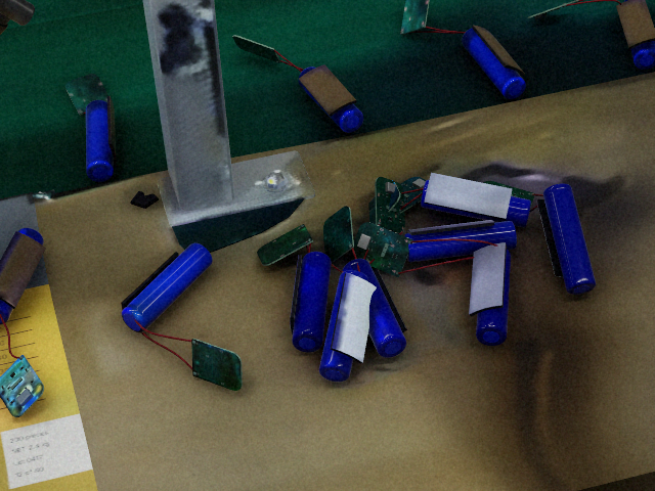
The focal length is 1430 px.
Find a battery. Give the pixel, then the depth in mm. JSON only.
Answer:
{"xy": [506, 82], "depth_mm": 992}

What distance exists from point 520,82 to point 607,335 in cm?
23.0

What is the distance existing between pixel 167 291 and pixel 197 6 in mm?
168

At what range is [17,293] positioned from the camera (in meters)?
0.852

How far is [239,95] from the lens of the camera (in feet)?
3.333

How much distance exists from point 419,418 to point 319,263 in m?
0.120

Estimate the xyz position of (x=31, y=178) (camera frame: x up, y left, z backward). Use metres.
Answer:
(0.045, 0.198, -0.959)

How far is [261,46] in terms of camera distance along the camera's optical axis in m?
1.020

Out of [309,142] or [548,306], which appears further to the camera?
[309,142]

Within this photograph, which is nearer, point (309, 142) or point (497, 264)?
point (497, 264)

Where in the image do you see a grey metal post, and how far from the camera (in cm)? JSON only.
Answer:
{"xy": [198, 140], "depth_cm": 88.0}

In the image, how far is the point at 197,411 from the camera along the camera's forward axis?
31.66 inches

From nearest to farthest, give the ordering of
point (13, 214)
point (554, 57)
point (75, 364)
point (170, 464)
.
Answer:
point (170, 464)
point (75, 364)
point (13, 214)
point (554, 57)

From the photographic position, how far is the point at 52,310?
0.862m

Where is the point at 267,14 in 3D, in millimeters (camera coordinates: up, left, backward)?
(174, 45, -1084)

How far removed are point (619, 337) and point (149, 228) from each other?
299mm

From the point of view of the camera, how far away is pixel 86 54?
1.055m

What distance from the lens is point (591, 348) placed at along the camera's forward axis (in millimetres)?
830

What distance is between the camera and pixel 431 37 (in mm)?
1059
